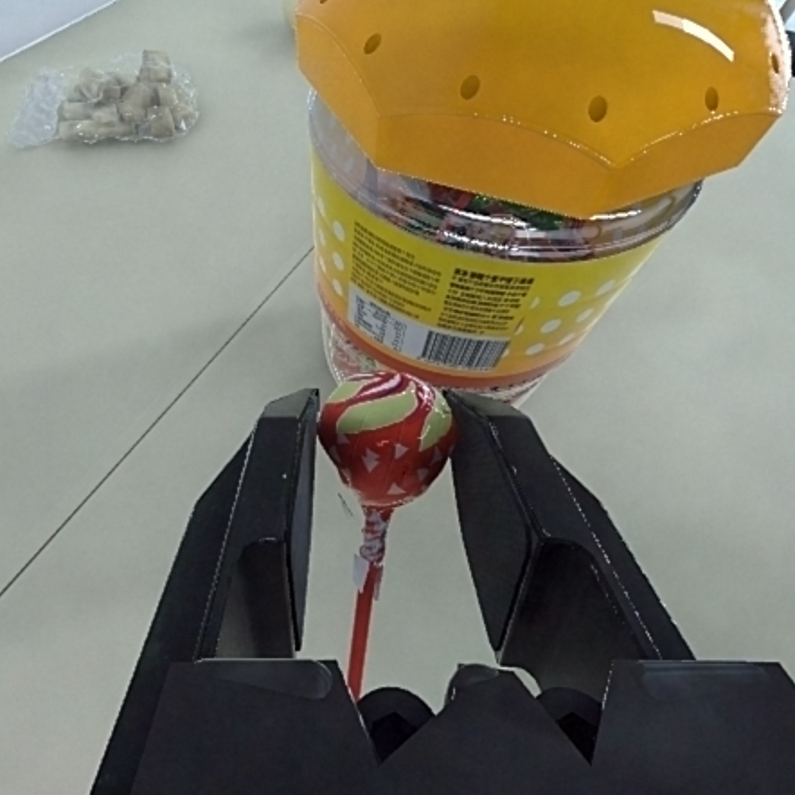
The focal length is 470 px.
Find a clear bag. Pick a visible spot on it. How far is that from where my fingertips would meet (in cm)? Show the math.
Where the fingertips would meet: at (381, 398), depth ≈ 10.8 cm
Clear bag: at (137, 80), depth ≈ 39.7 cm
Forward = object depth − fingertip depth = 39.7 − 10.8 = 28.9 cm
Right of the fingertips ≈ -18.6 cm
Down from the fingertips ≈ -26.6 cm
Total distance = √(forward² + right² + down²) = √(28.9² + (-18.6)² + (-26.6)²) = 43.5 cm
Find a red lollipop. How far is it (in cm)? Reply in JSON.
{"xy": [375, 414], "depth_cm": 8.2}
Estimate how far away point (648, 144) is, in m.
0.110
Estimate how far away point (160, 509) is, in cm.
25.9
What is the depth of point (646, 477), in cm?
27.7
